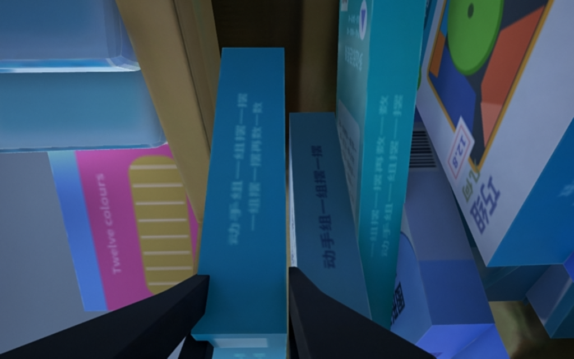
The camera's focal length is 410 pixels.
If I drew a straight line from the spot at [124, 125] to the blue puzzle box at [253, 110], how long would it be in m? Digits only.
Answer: 0.114
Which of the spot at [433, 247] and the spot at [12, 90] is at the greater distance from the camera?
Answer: spot at [12, 90]
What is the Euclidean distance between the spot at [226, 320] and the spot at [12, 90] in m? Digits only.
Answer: 0.200
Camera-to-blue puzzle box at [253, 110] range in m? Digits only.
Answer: 0.153
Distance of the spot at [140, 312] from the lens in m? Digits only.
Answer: 0.083
